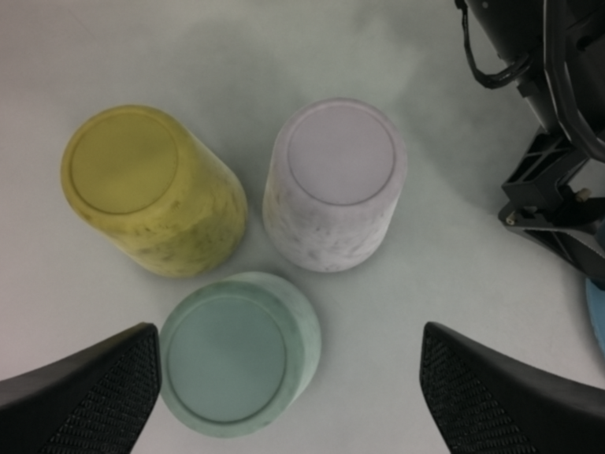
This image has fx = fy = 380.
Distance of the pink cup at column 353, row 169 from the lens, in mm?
around 153 millimetres
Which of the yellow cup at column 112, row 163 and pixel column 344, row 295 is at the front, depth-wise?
the yellow cup at column 112, row 163
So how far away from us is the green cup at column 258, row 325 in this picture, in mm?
around 140 millimetres
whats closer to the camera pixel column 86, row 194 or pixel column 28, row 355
pixel column 86, row 194
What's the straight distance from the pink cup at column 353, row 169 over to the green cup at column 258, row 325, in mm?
around 72 millimetres
